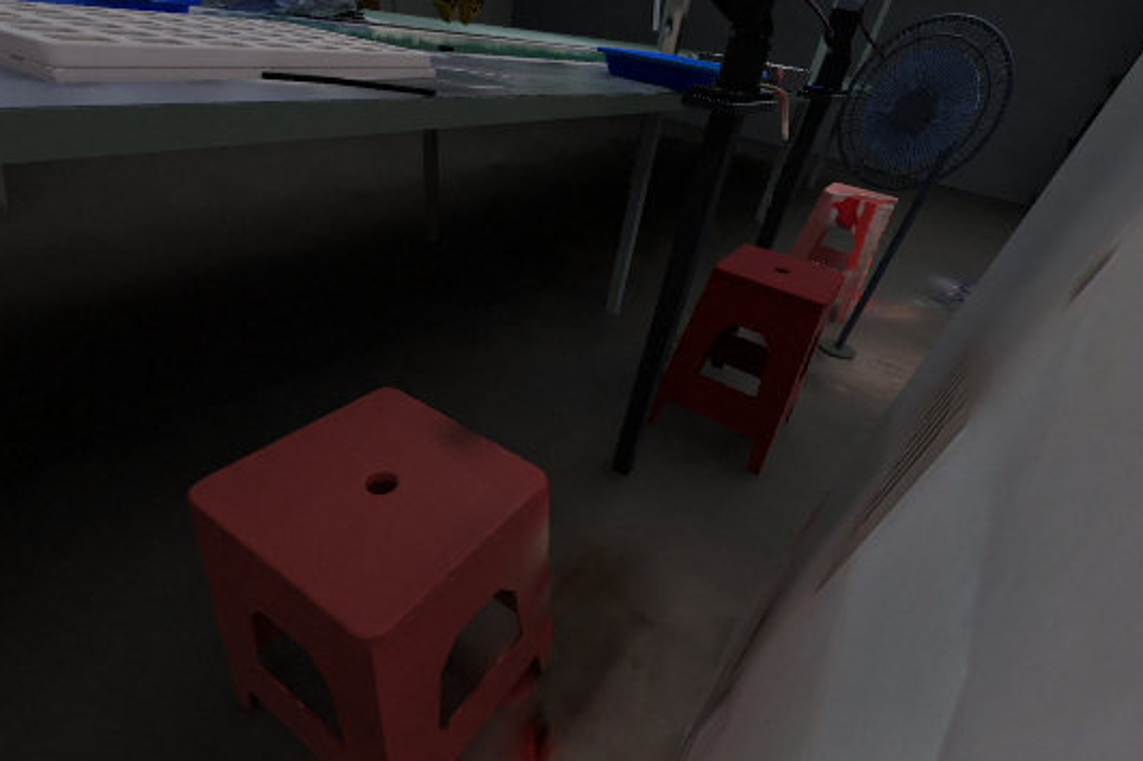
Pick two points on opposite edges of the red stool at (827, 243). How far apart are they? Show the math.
Physical size ≈ 29.6 cm
Opposite edges: (800, 232), (871, 262)
Apparent size = √((871 − 800)² + (262 − 232)²) = 77 px
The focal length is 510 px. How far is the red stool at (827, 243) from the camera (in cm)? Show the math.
Distance from the camera = focal length × physical size / apparent size = 510 × 29.6 / 77 = 196.1 cm
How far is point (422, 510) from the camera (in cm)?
50.4
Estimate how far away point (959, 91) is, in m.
1.359
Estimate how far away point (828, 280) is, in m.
1.193
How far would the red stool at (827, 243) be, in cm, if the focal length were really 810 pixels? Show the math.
Distance from the camera = focal length × physical size / apparent size = 810 × 29.6 / 77 = 311.4 cm
